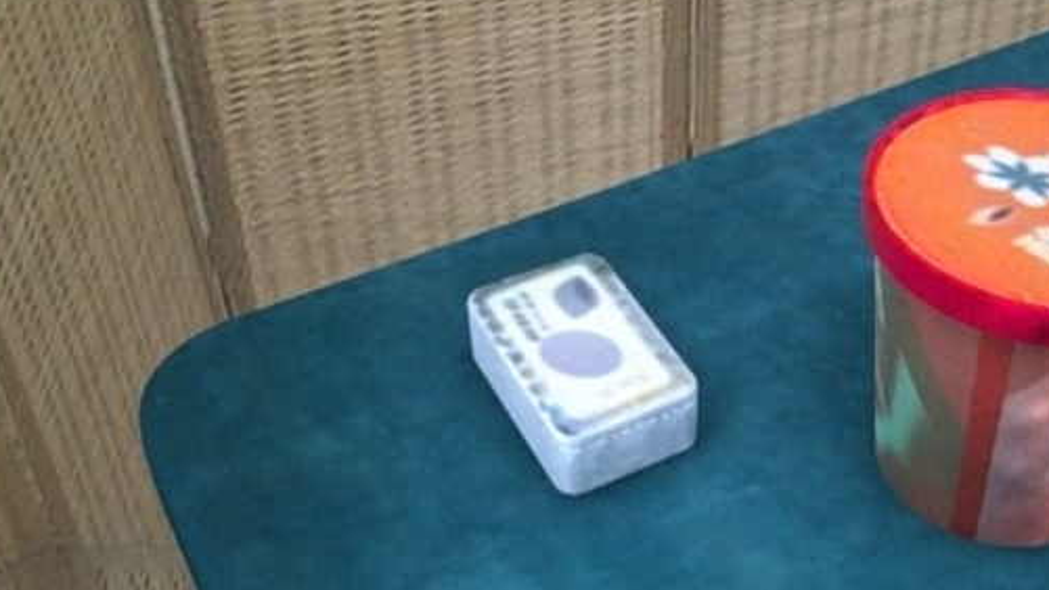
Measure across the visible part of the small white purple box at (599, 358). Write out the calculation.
Actual size ≈ 6.2 cm
Edge pixels: (511, 414), (653, 324)
Size in pixels = √((653 − 511)² + (414 − 324)²) = 168 px
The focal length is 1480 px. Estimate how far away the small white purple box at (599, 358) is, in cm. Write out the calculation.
Depth = focal length × actual size / size in pixels = 1480 × 6.2 / 168 = 54.6 cm
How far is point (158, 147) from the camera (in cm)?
132.8
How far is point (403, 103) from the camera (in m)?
1.44
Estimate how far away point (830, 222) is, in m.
0.65
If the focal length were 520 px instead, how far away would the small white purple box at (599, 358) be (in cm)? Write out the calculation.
Depth = focal length × actual size / size in pixels = 520 × 6.2 / 168 = 19.2 cm
